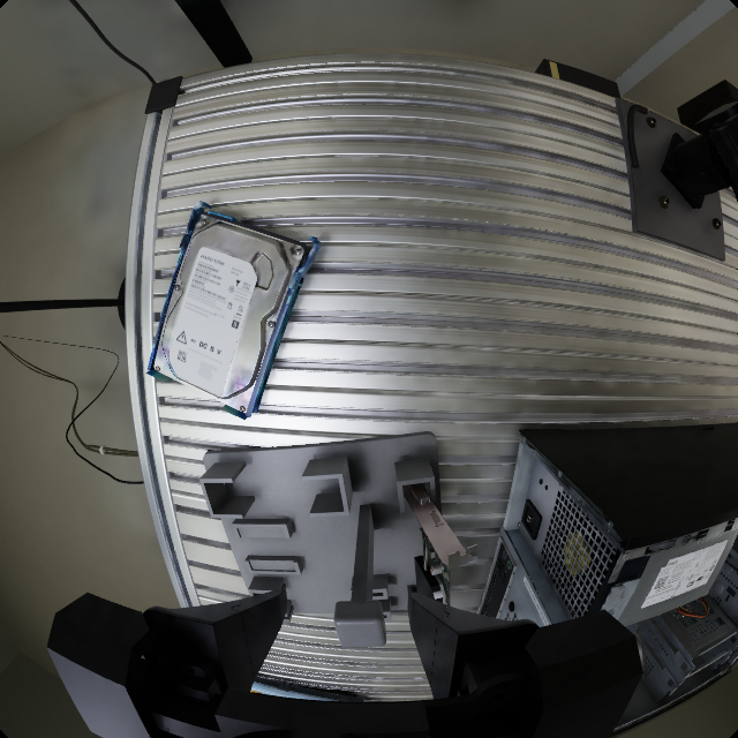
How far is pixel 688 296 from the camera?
26.7cm

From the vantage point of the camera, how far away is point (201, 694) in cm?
6.8

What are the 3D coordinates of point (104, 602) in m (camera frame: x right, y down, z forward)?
(-0.089, 0.078, 0.077)

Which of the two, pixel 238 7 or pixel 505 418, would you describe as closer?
pixel 505 418

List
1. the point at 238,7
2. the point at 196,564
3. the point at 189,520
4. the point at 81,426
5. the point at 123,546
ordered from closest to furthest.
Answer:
the point at 189,520, the point at 196,564, the point at 238,7, the point at 81,426, the point at 123,546

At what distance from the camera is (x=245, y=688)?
9.0cm

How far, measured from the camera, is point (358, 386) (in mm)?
296

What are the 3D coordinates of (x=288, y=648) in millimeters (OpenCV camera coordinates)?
(-106, 371, 361)

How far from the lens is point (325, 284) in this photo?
282 mm

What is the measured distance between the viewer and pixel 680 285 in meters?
0.270

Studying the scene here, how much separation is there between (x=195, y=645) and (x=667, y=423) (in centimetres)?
43.8

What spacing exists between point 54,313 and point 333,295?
5.226 feet

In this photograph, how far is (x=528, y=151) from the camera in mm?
265

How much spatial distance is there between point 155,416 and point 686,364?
0.564 m

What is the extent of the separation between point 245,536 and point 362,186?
1.113ft

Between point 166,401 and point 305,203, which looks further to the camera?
point 166,401

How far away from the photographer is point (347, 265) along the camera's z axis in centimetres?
29.2
